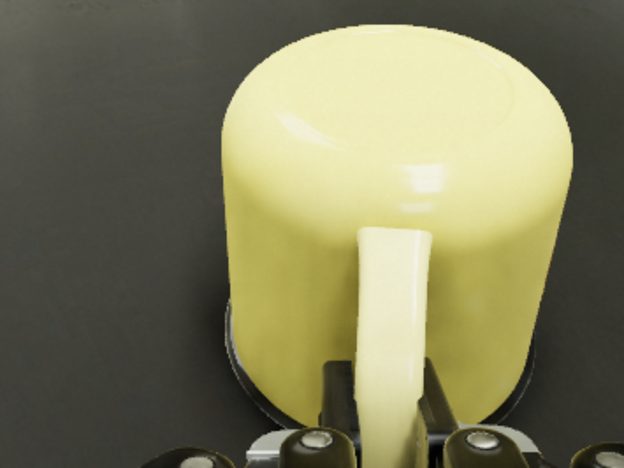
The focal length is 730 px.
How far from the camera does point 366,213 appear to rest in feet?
0.494

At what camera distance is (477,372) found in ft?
0.609

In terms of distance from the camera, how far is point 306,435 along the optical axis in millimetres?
121

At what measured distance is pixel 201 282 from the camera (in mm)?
247

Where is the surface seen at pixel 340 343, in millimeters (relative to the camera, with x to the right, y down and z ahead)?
(7, 25, 175)

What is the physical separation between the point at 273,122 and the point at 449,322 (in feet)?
0.197

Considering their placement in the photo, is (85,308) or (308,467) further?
(85,308)

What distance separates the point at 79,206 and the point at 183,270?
54mm

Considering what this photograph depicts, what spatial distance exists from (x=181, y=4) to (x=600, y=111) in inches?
9.07

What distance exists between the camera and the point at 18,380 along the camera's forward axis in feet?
0.715

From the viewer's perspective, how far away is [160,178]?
0.287 meters

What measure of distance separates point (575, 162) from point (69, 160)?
20.5 cm

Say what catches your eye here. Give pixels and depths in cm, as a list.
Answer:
- yellow cup (431, 169): 15.1 cm

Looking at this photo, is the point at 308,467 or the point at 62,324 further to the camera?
the point at 62,324

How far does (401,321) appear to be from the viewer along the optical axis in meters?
0.142

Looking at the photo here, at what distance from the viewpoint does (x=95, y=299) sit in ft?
0.790

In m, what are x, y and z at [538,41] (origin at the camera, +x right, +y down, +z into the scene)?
(0.118, -0.100, 0.373)
